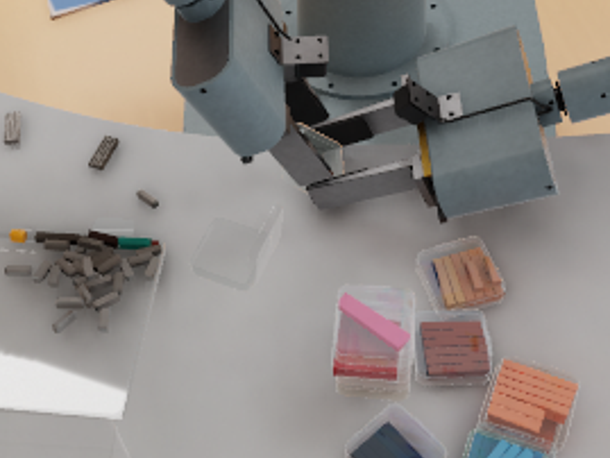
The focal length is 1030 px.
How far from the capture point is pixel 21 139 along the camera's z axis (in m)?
0.92

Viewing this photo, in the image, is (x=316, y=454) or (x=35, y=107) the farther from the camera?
(x=35, y=107)

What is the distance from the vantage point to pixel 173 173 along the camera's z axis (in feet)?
2.93

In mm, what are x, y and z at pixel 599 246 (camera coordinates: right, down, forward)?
(228, 13, 836)

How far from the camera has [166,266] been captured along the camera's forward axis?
0.84m

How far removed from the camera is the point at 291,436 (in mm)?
754

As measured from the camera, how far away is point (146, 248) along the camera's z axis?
83.8cm

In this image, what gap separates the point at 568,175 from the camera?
0.88 m

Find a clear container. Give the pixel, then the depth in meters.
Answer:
(221,264), 0.838 meters

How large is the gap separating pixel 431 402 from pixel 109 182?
335mm

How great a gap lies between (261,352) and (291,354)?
2.3cm

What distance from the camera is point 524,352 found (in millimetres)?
787

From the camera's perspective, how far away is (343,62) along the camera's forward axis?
1.43 meters

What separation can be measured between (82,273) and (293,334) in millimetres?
176

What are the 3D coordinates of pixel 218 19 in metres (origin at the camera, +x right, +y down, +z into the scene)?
(-0.059, -0.143, 0.691)

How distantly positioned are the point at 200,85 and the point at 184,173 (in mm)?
236
